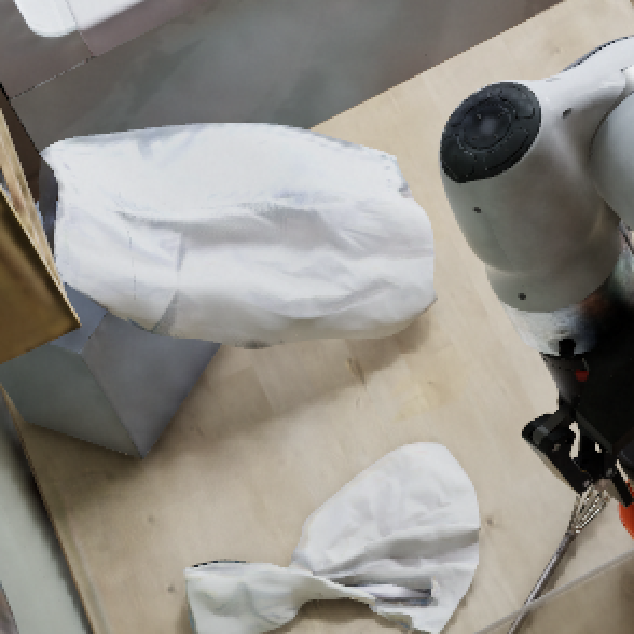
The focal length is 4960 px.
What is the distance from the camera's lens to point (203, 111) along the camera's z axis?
154.03 inches

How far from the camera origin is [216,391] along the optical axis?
3543 millimetres

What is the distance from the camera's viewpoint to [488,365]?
136.73 inches

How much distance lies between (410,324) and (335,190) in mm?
110

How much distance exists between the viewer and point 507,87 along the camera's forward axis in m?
3.012

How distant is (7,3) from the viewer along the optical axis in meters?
3.775

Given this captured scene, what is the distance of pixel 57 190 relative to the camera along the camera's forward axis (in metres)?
3.446

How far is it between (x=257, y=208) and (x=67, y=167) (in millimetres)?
137

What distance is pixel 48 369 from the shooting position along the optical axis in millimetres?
3485

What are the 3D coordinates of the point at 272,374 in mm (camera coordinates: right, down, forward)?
(-32, 41, 3535)

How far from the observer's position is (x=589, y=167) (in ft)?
9.968

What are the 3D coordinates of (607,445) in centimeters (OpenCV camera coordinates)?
(17.9, 7.9, 306.7)

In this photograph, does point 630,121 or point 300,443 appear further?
point 300,443

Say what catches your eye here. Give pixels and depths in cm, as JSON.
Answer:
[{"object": "white cloth", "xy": [300, 199], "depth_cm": 349.7}, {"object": "crumpled white sheet", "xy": [384, 542], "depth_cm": 338.7}]

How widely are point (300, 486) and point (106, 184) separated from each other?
0.829 ft

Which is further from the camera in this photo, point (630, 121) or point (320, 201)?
point (320, 201)

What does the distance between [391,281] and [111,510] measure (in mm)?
256
